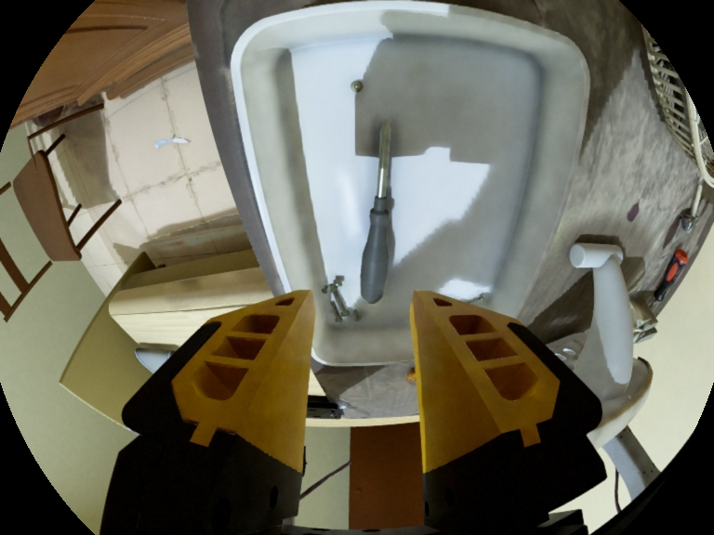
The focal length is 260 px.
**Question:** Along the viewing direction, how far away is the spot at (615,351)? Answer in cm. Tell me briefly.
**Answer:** The depth is 13.5 cm.

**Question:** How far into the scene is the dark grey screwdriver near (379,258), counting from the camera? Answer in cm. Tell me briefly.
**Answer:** Somewhere near 16.3 cm.

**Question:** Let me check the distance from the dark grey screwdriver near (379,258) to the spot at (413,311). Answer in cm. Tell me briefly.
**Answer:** Around 7.6 cm, point to point.

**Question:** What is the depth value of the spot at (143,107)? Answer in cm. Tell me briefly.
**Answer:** 69.6 cm from the camera.

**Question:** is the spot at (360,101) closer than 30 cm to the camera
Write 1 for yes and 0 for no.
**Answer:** 1

